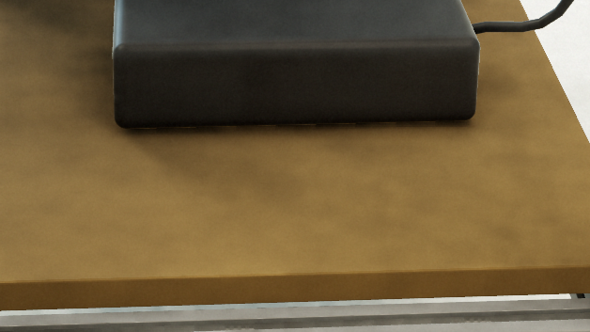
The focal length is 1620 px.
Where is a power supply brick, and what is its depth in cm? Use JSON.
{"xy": [161, 36], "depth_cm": 61.0}
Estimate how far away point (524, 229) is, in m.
0.562
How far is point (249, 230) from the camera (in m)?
0.555
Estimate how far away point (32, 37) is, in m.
0.690
